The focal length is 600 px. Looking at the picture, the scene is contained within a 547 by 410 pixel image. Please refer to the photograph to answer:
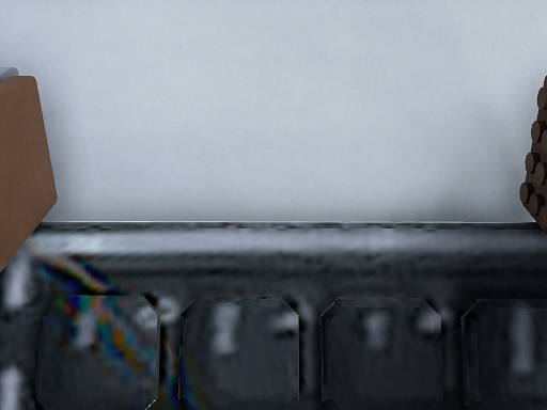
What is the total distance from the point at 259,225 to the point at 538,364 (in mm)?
42

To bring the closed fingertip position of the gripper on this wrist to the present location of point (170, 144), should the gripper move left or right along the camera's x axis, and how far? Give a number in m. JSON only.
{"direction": "left", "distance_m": 0.020}

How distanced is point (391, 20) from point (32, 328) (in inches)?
3.02

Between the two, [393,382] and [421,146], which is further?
[421,146]

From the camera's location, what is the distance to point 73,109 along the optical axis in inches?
4.13

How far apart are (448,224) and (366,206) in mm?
17

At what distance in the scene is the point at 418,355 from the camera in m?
0.08

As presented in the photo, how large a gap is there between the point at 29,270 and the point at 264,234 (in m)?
0.03

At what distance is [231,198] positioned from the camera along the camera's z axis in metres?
0.10

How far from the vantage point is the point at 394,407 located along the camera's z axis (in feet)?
0.26

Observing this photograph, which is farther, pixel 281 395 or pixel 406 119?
pixel 406 119

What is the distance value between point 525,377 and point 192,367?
44 millimetres

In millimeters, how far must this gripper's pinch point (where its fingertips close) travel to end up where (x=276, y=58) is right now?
13

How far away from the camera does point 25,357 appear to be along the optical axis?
0.280ft

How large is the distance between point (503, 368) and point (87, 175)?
0.07 metres

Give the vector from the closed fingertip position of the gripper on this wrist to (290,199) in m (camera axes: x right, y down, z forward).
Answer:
(0.001, 0.013, 0.002)

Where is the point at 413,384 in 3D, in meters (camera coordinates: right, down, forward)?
(0.019, 0.024, 0.080)

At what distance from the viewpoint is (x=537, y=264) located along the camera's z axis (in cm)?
8.5

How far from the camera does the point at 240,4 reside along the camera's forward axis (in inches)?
4.21

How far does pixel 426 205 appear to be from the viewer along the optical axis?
0.10m

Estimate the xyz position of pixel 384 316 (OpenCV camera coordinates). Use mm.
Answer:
(15, 15, 82)

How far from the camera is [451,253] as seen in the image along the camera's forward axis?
8.6cm

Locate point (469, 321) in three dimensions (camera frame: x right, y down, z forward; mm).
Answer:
(27, 16, 82)
